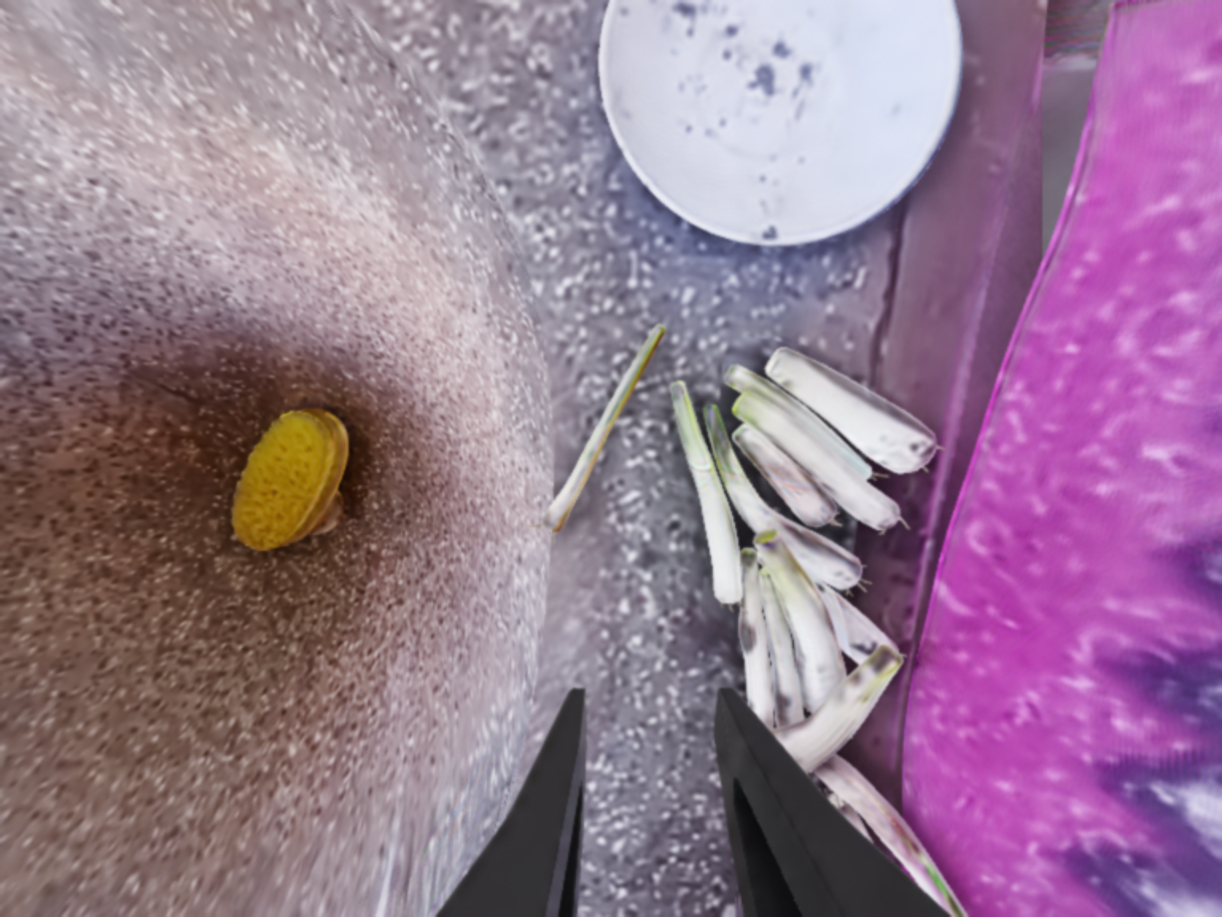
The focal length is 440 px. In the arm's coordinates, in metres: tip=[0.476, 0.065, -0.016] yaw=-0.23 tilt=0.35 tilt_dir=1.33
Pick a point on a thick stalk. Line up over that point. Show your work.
Thick stalk: pixel (879, 435)
Going straight down, the gripper lands at: (635, 611)
Offset right in the picture ≈ 0.073 m
Offset up in the picture ≈ 0.060 m
Picture right, in the arm's axes = (cos(yaw), sin(yaw)) = (cos(-0.23), sin(-0.23)) = (0.974, -0.228)
Picture up, in the arm's axes = (-sin(yaw), cos(yaw)) = (0.228, 0.974)
Move = offset right · picture right + offset up · picture up = 0.073 · (0.974, -0.228) + 0.060 · (0.228, 0.974) = (0.085, 0.042) m
Target = tip + move = (0.476, 0.065) + (0.085, 0.042) = (0.561, 0.107) m
Distance to move = √(0.085² + 0.042²) = 0.095 m
Lined up before the move (within 0.02 m)? 0.095 ≥ 0.02, so no
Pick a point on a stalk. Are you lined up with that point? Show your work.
Stalk: pixel (562, 508)
Going straight down, the gripper lands at: (635, 611)
Offset right in the picture ≈ -0.024 m
Offset up in the picture ≈ 0.037 m
Picture right, in the arm's axes = (cos(yaw), sin(yaw)) = (cos(-0.23), sin(-0.23)) = (0.974, -0.228)
Picture up, in the arm's axes = (-sin(yaw), cos(yaw)) = (0.228, 0.974)
Move = offset right · picture right + offset up · picture up = -0.024 · (0.974, -0.228) + 0.037 · (0.228, 0.974) = (-0.015, 0.042) m
Target = tip + move = (0.476, 0.065) + (-0.015, 0.042) = (0.461, 0.107) m
Distance to move = √((-0.015)² + 0.042²) = 0.045 m
Lined up (within 0.02 m)? 0.045 ≥ 0.02, so no
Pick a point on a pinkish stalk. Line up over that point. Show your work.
Pinkish stalk: pixel (791, 491)
Going straight down, the gripper lands at: (635, 611)
Offset right in the picture ≈ 0.050 m
Offset up in the picture ≈ 0.042 m
Picture right, in the arm's axes = (cos(yaw), sin(yaw)) = (cos(-0.23), sin(-0.23)) = (0.974, -0.228)
Picture up, in the arm's axes = (-sin(yaw), cos(yaw)) = (0.228, 0.974)
Move = offset right · picture right + offset up · picture up = 0.050 · (0.974, -0.228) + 0.042 · (0.228, 0.974) = (0.058, 0.030) m
Target = tip + move = (0.476, 0.065) + (0.058, 0.030) = (0.534, 0.095) m
Distance to move = √(0.058² + 0.030²) = 0.065 m
Lined up before the move (within 0.02 m)? 0.065 ≥ 0.02, so no
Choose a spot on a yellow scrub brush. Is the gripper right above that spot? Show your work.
Yellow scrub brush: pixel (282, 478)
Going straight down, the gripper lands at: (635, 611)
Offset right in the picture ≈ -0.267 m
Offset up in the picture ≈ 0.033 m
Picture right, in the arm's axes = (cos(yaw), sin(yaw)) = (cos(-0.23), sin(-0.23)) = (0.974, -0.228)
Picture up, in the arm's axes = (-sin(yaw), cos(yaw)) = (0.228, 0.974)
Move = offset right · picture right + offset up · picture up = -0.267 · (0.974, -0.228) + 0.033 · (0.228, 0.974) = (-0.253, 0.093) m
Target = tip + move = (0.476, 0.065) + (-0.253, 0.093) = (0.223, 0.158) m
Distance to move = √((-0.253)² + 0.093²) = 0.270 m
Lined up (within 0.02 m)? 0.270 ≥ 0.02, so no
